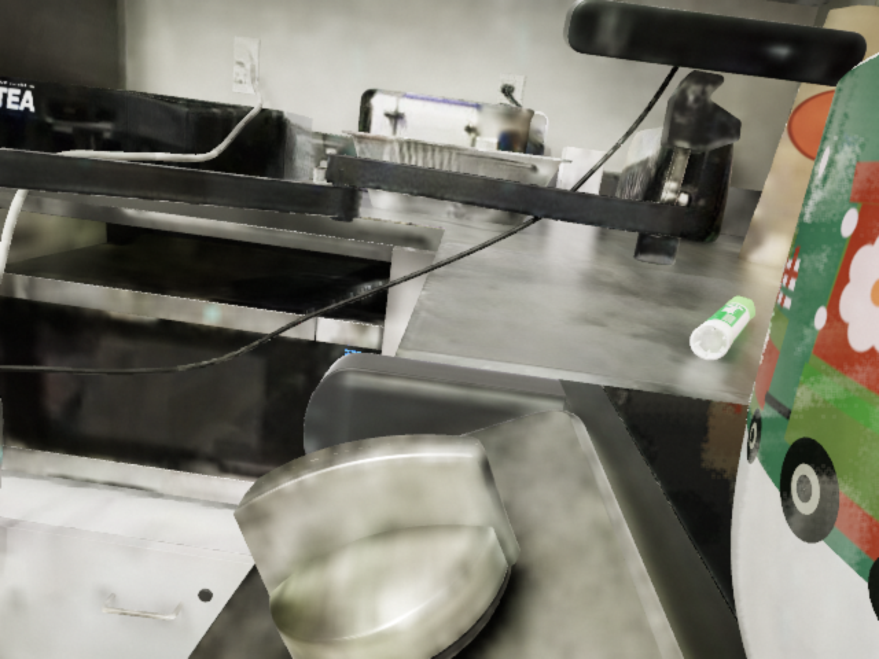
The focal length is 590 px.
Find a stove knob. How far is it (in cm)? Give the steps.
Pixel: (412, 521)
Edge pixels: (267, 591), (505, 508)
Size in the image = √((505 − 267)² + (591 − 508)²) = 252 px
True size ≈ 5.3 cm
Distance from the camera = focal length × true size ÷ size in the image = 590 × 5.3 ÷ 252 = 12.4 cm
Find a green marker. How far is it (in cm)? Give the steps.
Pixel: (732, 320)
Edge pixels: (708, 318), (733, 343)
Size in the image = √((733 − 708)² + (343 − 318)²) = 35 px
True size ≈ 1.9 cm
Distance from the camera = focal length × true size ÷ size in the image = 590 × 1.9 ÷ 35 = 32.0 cm
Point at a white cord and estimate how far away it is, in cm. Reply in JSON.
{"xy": [128, 154], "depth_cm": 72.5}
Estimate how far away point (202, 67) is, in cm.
125.5
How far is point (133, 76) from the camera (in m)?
1.267
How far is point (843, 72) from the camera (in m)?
0.346
